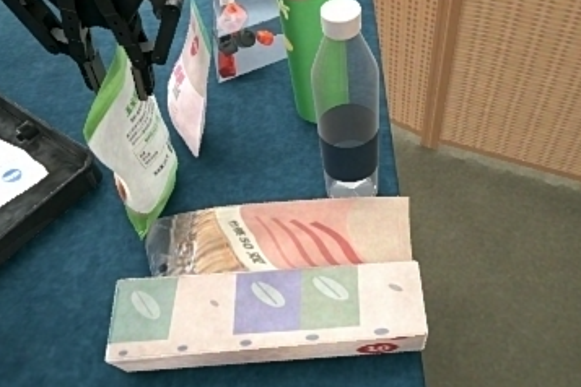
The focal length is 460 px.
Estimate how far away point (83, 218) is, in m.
0.532
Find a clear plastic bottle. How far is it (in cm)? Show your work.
Pixel: (340, 150)
Edge pixels: (314, 98), (378, 98)
Size in the image = 378 − 314 = 64 px
True size ≈ 5.5 cm
Depth = focal length × true size ÷ size in the image = 460 × 5.5 ÷ 64 = 39.5 cm
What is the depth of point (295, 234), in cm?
45.6
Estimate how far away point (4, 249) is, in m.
0.498
